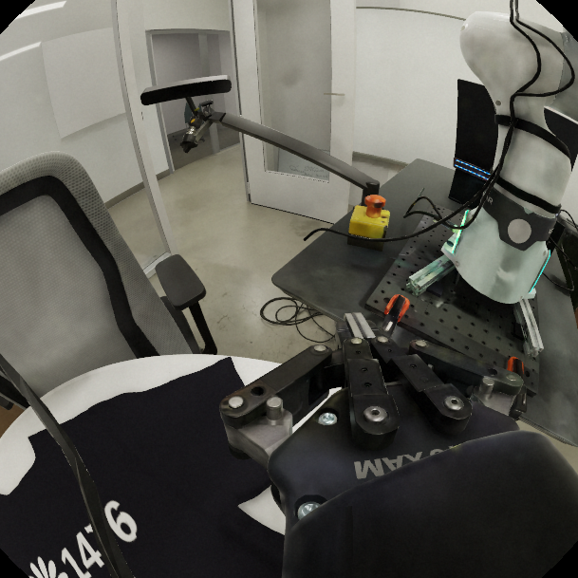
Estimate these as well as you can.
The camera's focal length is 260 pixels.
distance camera the surface at (210, 344)
Use inches. A rough figure will do. Digits only.
=> 29
Tell me the distance from the viewpoint to the surface at (102, 394). Use inches. A rough figure will do. Digits only.
=> 12
how much further is the surface at (27, 182) than the surface at (288, 445) from the cam
Use inches. A rough figure will do. Digits only.
=> 3
How far is the surface at (42, 390) from the surface at (27, 182)? Use inches. A rough figure will do. Digits only.
=> 18
Estimate how far from the lens the surface at (14, 212) is. Use inches. A rough figure will do. Digits only.
=> 6
Which one is less deep in the scene, the surface at (279, 300) or the surface at (42, 390)?
=> surface at (42, 390)
Estimate the distance that separates the surface at (14, 212) and the surface at (288, 445). Use inches. A rough figure will do. Digits only.
=> 12
